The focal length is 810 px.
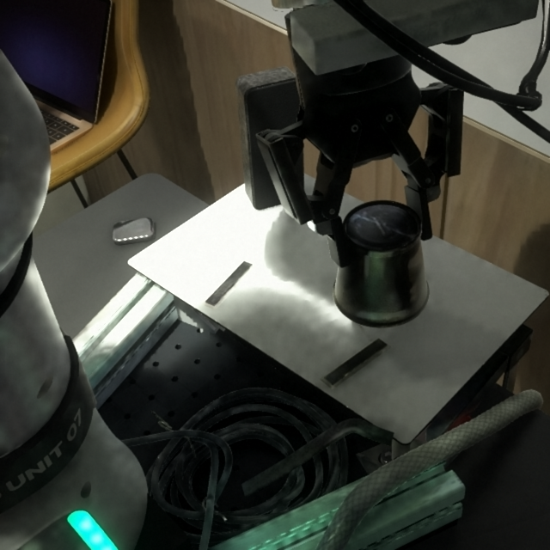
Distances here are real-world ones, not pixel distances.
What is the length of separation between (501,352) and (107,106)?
92.7 cm

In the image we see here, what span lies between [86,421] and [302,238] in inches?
13.05

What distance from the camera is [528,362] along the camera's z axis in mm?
1185

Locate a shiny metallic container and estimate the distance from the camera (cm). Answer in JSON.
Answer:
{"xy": [388, 284], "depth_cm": 56.7}

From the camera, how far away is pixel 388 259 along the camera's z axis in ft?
1.82

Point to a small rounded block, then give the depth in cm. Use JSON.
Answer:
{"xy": [143, 234], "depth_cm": 82.8}

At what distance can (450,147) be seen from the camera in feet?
1.81

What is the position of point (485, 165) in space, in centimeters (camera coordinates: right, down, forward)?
(26.9, -14.0, 103.7)

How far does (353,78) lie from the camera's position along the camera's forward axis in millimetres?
494

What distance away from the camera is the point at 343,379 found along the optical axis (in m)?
0.61

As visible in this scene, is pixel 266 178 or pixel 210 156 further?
pixel 210 156

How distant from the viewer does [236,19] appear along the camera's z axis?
4.228 ft

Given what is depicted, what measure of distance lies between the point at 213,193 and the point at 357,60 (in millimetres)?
1275

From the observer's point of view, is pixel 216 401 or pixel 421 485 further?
pixel 216 401

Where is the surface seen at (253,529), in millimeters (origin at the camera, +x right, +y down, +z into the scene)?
(-14, 168, 536)

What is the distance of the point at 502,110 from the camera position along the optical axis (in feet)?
3.17

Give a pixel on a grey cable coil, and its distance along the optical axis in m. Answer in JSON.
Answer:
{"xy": [209, 443], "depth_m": 0.593}

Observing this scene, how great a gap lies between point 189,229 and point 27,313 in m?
0.38

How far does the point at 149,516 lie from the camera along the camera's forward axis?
52.6cm
